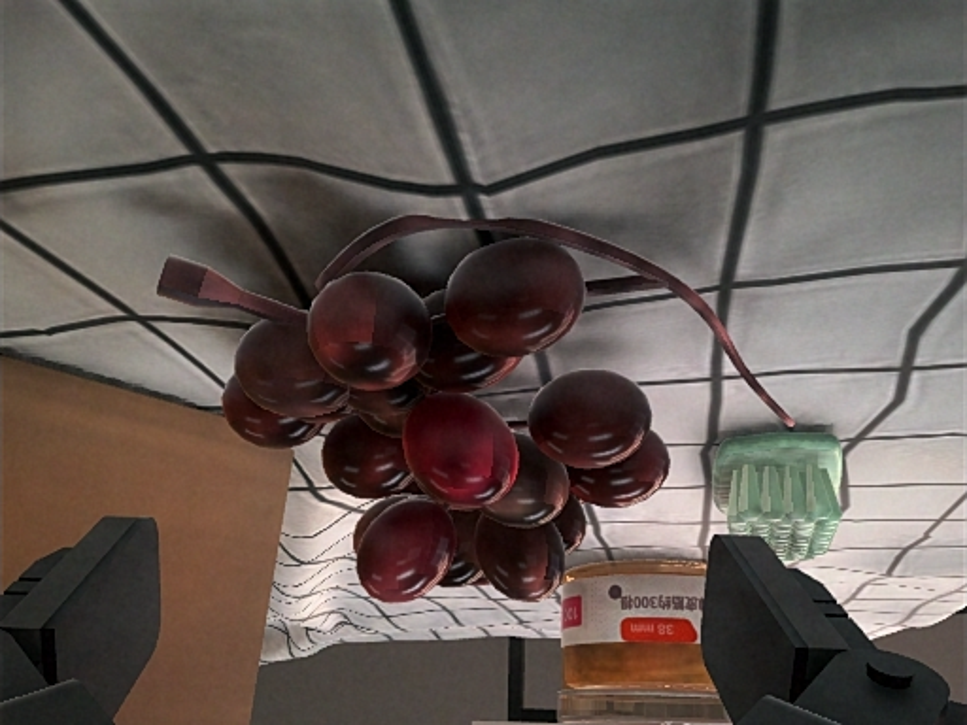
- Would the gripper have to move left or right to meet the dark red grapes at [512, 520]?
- right
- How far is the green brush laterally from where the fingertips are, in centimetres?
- right by 7.9 centimeters
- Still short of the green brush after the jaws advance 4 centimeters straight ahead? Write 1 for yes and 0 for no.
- 1
